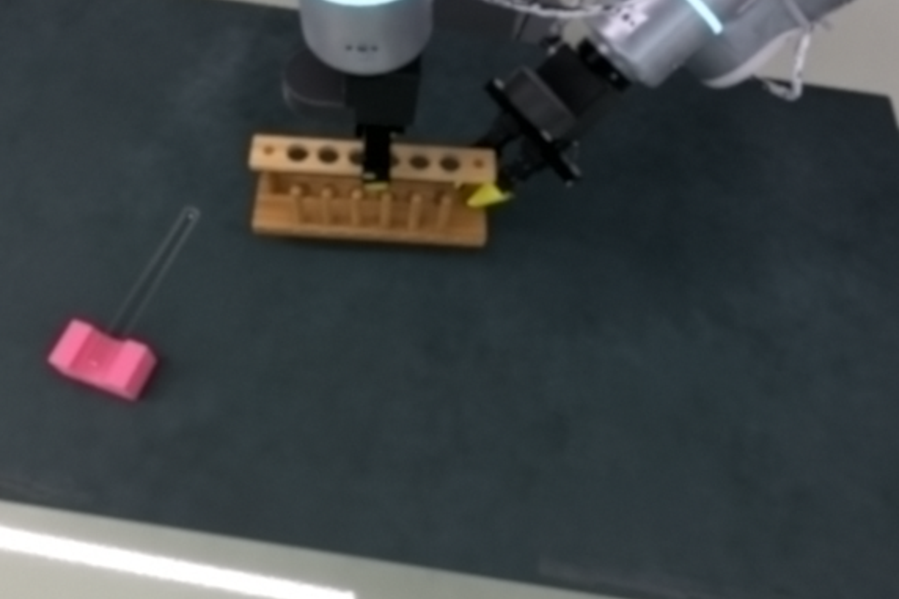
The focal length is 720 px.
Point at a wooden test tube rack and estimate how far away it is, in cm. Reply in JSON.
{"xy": [377, 214], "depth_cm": 75.5}
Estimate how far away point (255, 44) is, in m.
0.923
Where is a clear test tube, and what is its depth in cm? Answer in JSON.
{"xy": [148, 285], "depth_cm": 71.9}
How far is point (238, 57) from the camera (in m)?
0.911
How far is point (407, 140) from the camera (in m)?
0.865
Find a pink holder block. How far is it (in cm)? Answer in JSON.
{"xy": [128, 379], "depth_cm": 66.2}
